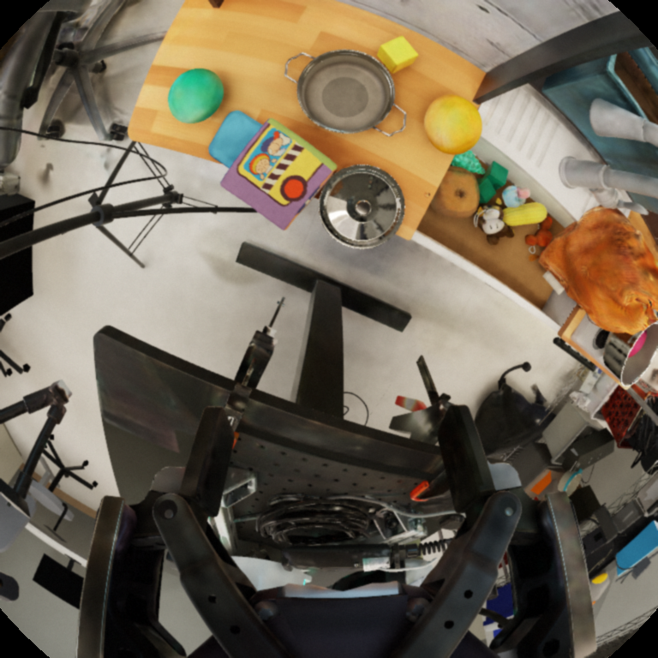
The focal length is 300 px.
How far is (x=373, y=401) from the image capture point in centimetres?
120.8

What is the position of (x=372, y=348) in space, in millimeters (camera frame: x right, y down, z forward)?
(159, 71, 1084)

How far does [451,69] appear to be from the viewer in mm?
231

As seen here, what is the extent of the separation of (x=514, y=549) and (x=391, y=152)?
351 millimetres

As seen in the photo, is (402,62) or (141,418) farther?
(141,418)

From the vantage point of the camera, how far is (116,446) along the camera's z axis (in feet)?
1.14

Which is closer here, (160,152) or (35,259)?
(160,152)

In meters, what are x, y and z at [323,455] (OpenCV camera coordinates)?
(-0.006, 0.141, 0.311)

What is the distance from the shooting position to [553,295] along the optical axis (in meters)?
0.44

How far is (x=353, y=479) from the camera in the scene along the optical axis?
330 millimetres

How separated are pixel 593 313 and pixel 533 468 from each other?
1201 mm

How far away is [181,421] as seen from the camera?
30.7 centimetres

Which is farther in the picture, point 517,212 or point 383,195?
point 517,212

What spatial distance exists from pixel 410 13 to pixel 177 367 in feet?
1.48

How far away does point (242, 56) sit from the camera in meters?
0.23

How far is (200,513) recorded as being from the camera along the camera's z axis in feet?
0.25

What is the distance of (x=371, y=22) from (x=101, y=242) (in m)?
1.15
